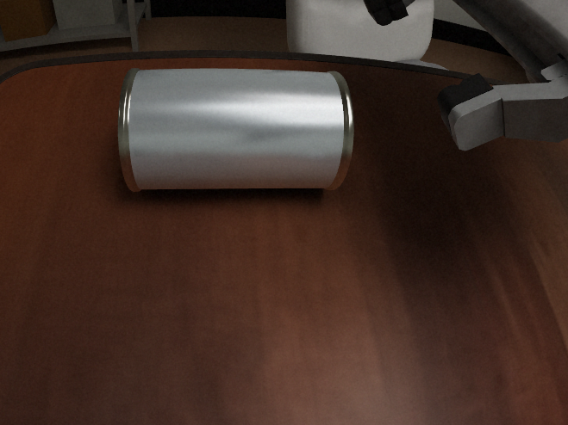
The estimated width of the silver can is 5 cm.
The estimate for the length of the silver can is 9 cm.
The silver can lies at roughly 13 cm from the camera.
